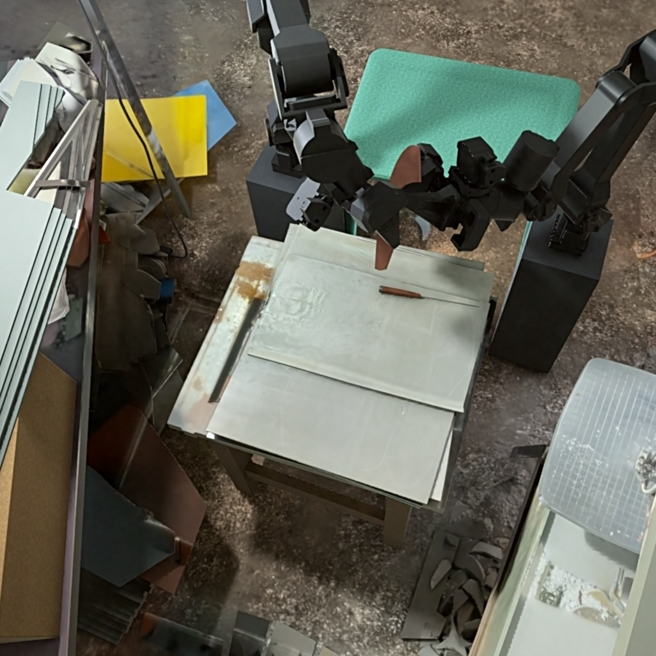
Tell me how far into the scene the large grey sheet located at (371, 448) sits, measured from the camera. Roughly is fine.
Answer: approximately 103 centimetres
Which of the grey offcut located at (284, 642) and the carton located at (35, 491) is at the front, depth-wise?
Answer: the carton
Find the distance between the spot at pixel (418, 371) and the camera. Roughly is fine.
Answer: approximately 108 centimetres
Could you estimate how far the spot at pixel (301, 350) is from the camera? Roughly is fine.
Answer: approximately 111 centimetres
Can you tell how far the spot at pixel (103, 232) is from the camera? Roughly is fine.
Answer: approximately 138 centimetres
Along the viewing direction, how far away is the spot at pixel (435, 142)? Roughly is fine.
Answer: approximately 148 centimetres
